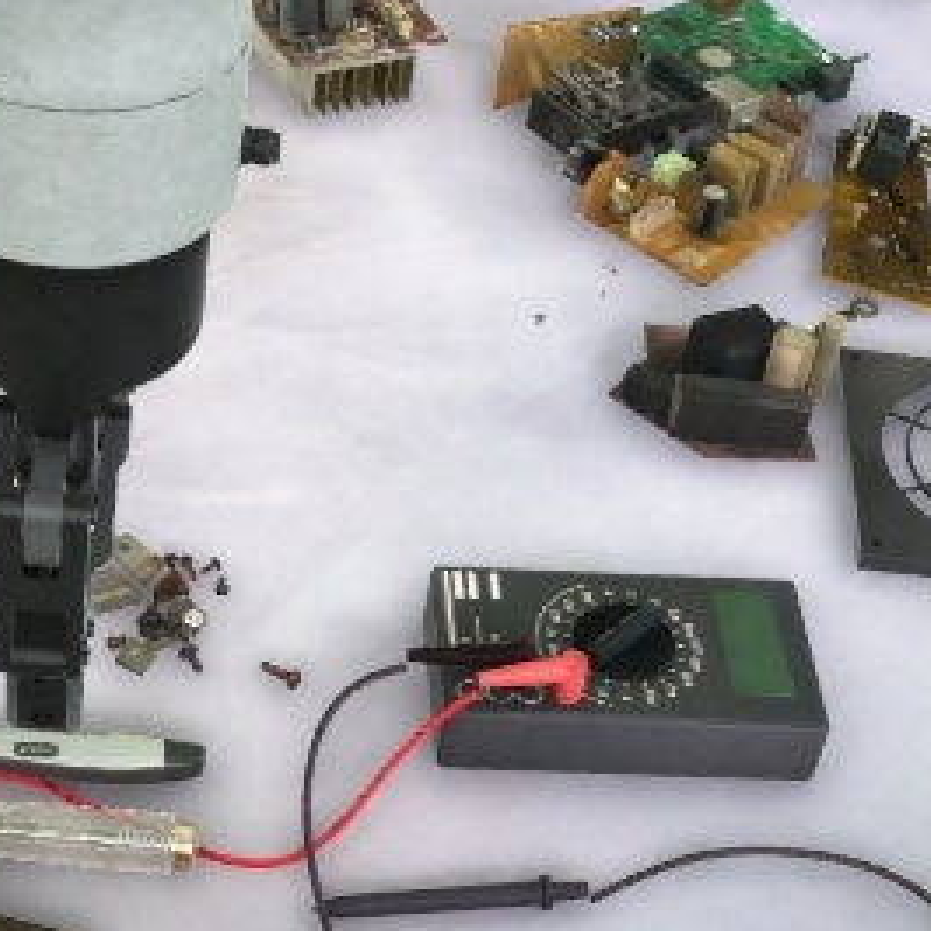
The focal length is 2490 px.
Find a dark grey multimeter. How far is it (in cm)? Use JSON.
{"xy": [561, 684], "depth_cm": 83.7}
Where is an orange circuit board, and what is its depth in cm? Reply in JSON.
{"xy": [684, 201], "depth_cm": 110.0}
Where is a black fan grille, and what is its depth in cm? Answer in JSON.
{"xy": [901, 547], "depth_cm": 94.1}
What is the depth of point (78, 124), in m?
0.589
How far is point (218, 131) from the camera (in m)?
0.614
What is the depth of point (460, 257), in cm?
106.2
